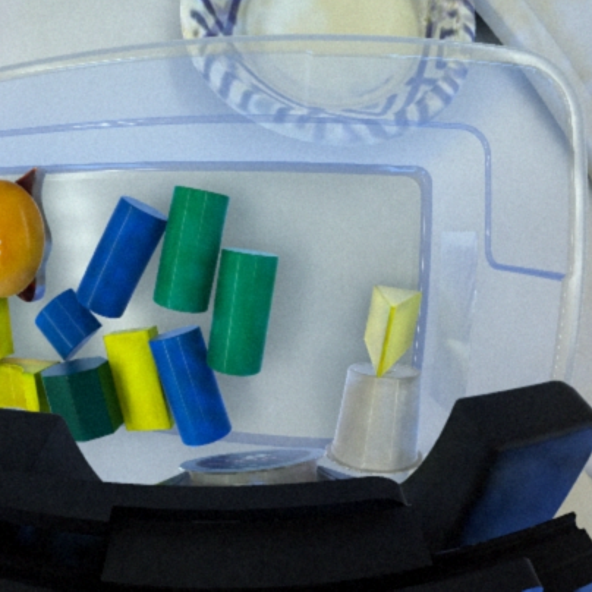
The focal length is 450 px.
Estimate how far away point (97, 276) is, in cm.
22.0
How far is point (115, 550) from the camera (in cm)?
3.3
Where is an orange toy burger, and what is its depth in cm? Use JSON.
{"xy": [12, 258], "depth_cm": 23.0}
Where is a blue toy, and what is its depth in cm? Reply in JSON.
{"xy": [119, 261], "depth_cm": 21.8}
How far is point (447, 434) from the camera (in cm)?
5.2
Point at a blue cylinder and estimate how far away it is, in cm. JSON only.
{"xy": [200, 421], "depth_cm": 21.3}
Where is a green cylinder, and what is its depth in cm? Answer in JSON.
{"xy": [185, 232], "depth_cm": 21.1}
